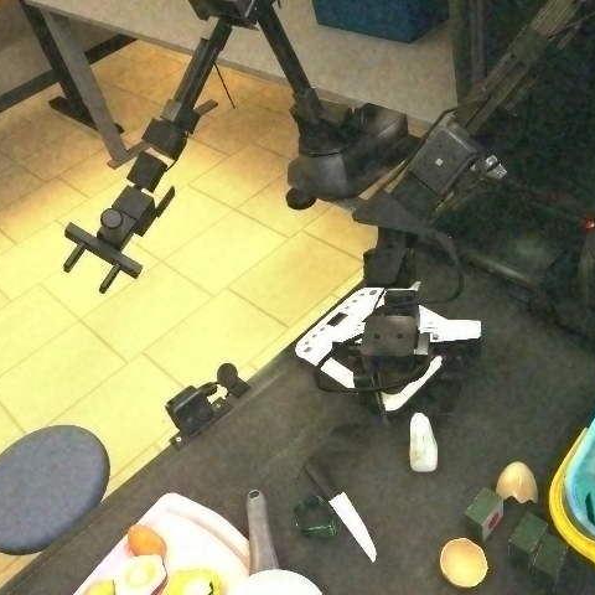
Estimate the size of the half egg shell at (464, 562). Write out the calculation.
True span ≈ 4.3 cm
Opposite edges: (441, 570), (484, 556)
Apparent span = √((484 - 441)² + (570 - 556)²) = 45 px
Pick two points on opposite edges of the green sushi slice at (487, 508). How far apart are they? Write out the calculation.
True span ≈ 4.9 cm
Opposite edges: (469, 533), (498, 494)
Apparent span = √((498 - 469)² + (533 - 494)²) = 49 px
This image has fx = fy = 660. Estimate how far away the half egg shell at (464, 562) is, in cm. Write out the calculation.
Distance = focal length · true span / apparent span = 660 · 4.3 / 45 = 63.1 cm
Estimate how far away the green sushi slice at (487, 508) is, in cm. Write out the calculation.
Distance = focal length · true span / apparent span = 660 · 4.9 / 49 = 66.0 cm
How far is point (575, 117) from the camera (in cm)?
89.0
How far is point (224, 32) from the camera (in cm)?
83.3
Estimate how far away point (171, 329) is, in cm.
208.1
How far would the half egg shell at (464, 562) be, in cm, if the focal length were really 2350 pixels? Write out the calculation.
Distance = focal length · true span / apparent span = 2350 · 4.3 / 45 = 224.6 cm
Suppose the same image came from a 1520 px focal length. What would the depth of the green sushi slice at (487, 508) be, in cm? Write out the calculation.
Distance = focal length · true span / apparent span = 1520 · 4.9 / 49 = 152.0 cm
